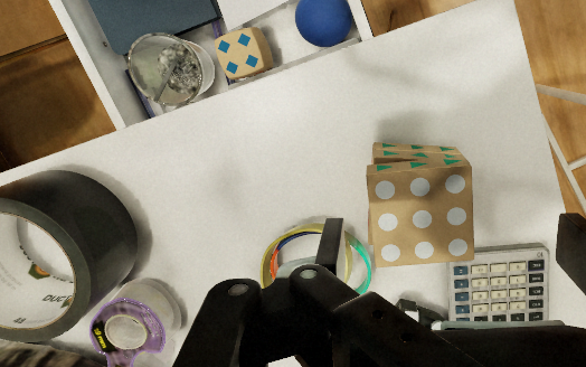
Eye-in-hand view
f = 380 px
Estimate depth: the puzzle cube at (413, 198). [cm] Round it. Digits only. -> 20
Which object, the black cylinder at (11, 291) or pixel (107, 30), has more distance to the camera? -> pixel (107, 30)
Could you check which is nearer to the camera, the tape dispenser at (126, 355) or the clear round container at (140, 60)? -> tape dispenser
